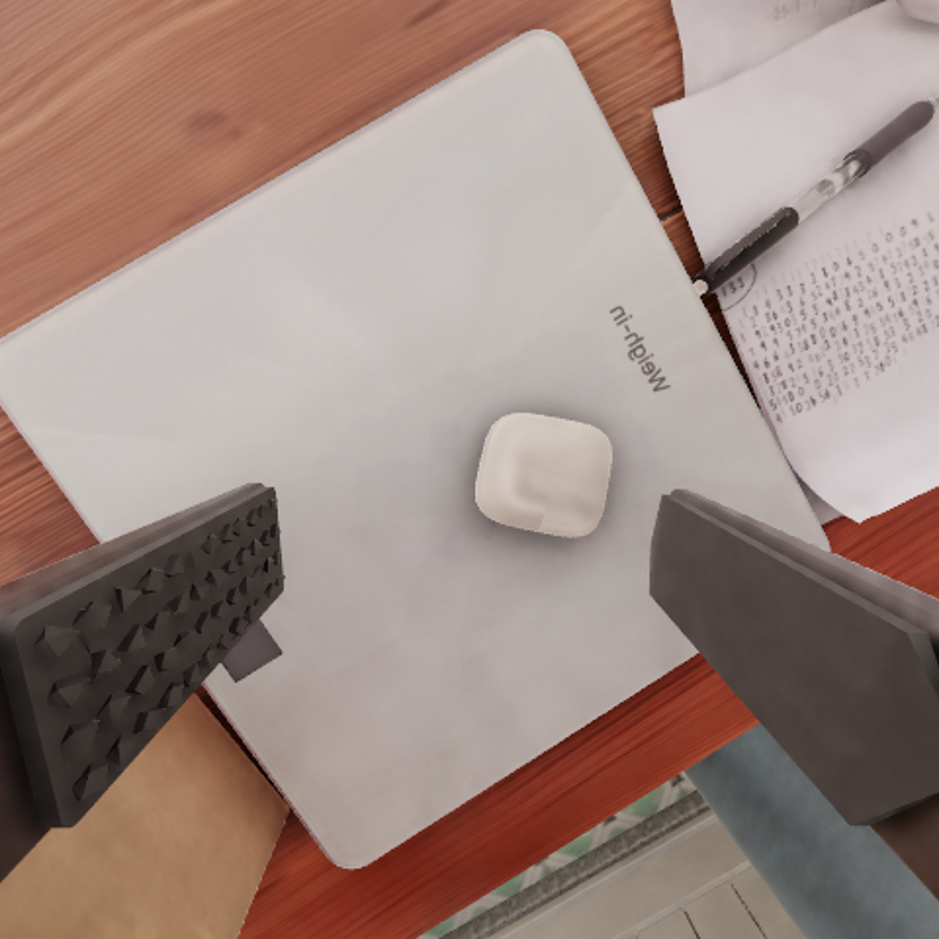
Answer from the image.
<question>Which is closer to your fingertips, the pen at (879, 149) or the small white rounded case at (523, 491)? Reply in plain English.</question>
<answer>It would be the small white rounded case.</answer>
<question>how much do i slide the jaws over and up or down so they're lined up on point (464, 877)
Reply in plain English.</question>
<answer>That's 0 cm left and 21 cm down.</answer>
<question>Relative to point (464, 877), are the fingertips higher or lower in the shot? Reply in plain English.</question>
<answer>In the shot, the fingertips appear higher than point (464, 877).</answer>
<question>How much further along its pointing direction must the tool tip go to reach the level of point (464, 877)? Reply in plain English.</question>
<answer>6 cm in the pointing direction.</answer>
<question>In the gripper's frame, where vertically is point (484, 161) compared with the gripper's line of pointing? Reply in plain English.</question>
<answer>Estimate: 12 cm up.</answer>
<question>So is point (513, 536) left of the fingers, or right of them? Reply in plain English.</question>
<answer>Right, judging by the image.</answer>
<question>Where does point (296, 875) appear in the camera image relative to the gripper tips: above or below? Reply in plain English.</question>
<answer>Point (296, 875) appears below the gripper tips in the camera image.</answer>
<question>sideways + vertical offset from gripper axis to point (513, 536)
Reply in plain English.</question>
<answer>Go 2 cm right and 3 cm down.</answer>
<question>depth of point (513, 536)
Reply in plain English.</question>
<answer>Around 16 cm.</answer>
